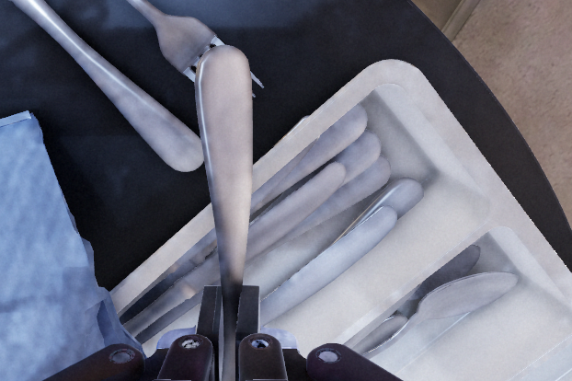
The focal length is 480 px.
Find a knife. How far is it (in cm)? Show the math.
Location: (289, 290)
Endpoints: (318, 255), (336, 278)
Apparent size = sqrt((336 - 318)^2 + (278 - 255)^2) = 29 px
Actual size: about 1.6 cm
Distance = focal length * actual size / apparent size = 480 * 1.6 / 29 = 26.5 cm
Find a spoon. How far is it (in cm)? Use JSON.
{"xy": [447, 299], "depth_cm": 28.9}
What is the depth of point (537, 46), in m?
1.042
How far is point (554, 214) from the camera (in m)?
0.287
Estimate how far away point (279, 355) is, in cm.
12.8
